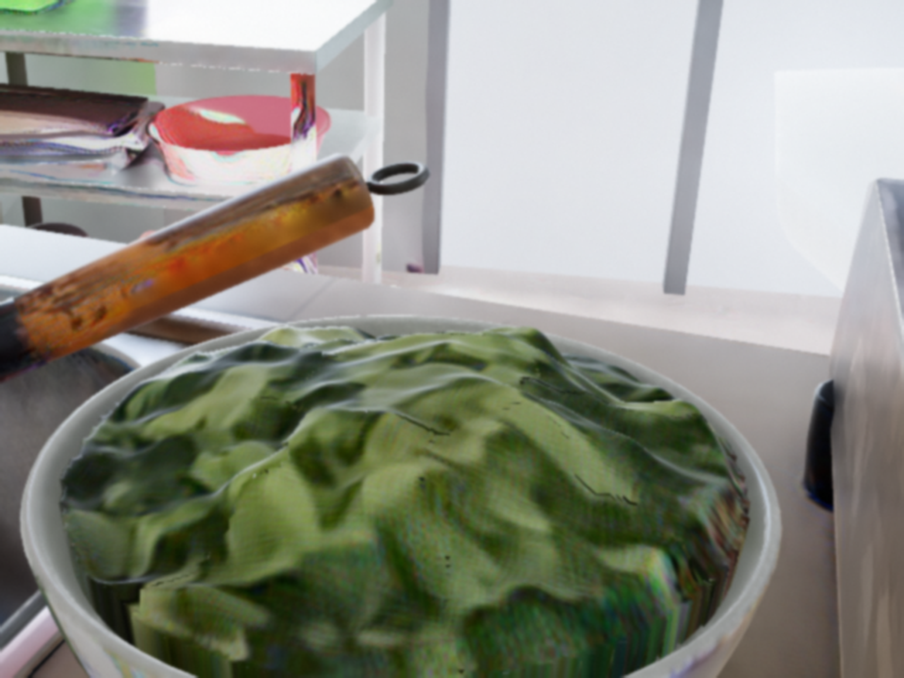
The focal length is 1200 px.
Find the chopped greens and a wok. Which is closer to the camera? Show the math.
Chopped greens: pixel (466, 373), depth ≈ 25.1 cm
Wok: pixel (112, 280), depth ≈ 45.9 cm
Depths: 25.1 < 45.9
Closer to the camera: chopped greens
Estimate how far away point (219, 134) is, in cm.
188.9
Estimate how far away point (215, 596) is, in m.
0.207
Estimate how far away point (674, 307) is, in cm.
223.9
